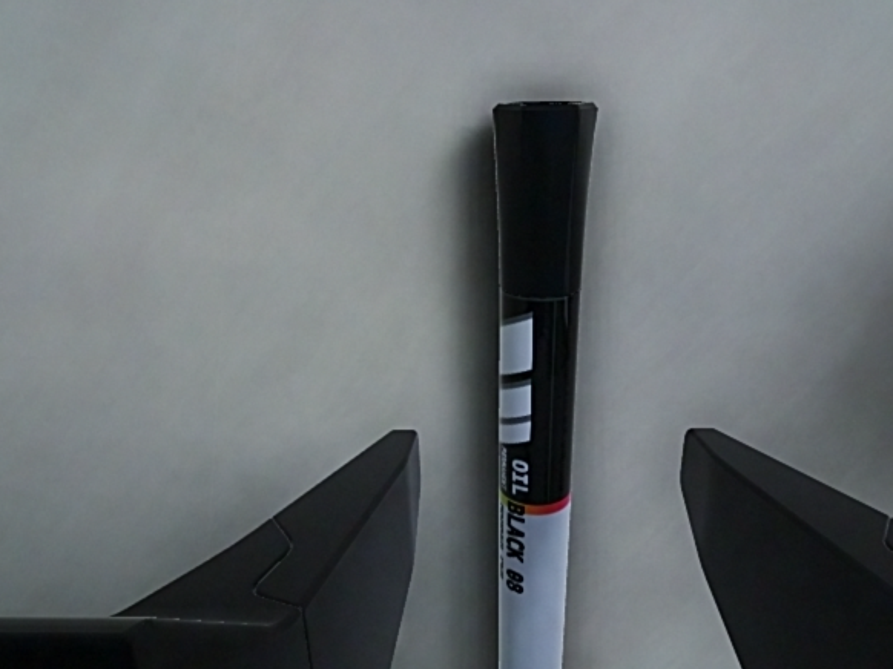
Prompt: how far sideways is pixel column 187, row 557 from the tool tip
Round it.
Response: 3 inches to the left

Prompt: On which side, left or right, of the fingers is pixel column 853, row 315?
Response: right

Prompt: To aim the TCP right at pixel column 494, row 651, is that up or down in the image?
Response: down

Prompt: What vertical jog, in the end effector's frame, puts the fingertips in line with pixel column 187, row 557? Round it.
Response: 2 inches down

